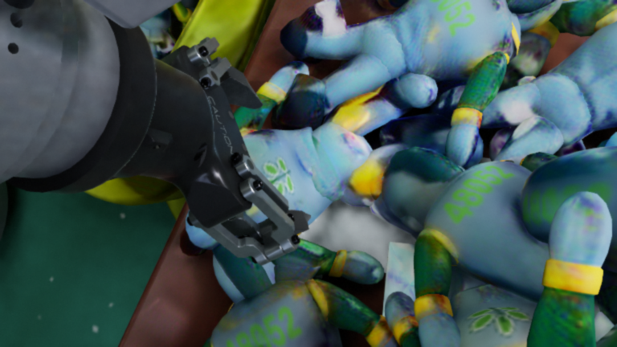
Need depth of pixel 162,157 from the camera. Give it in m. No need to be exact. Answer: 0.18
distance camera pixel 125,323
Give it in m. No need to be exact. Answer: 0.98
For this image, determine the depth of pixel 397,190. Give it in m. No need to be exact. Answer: 0.36
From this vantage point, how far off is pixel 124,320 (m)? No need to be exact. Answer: 0.98
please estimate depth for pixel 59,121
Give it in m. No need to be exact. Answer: 0.12
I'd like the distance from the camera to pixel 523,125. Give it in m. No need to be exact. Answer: 0.38
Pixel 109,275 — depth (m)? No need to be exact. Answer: 1.00
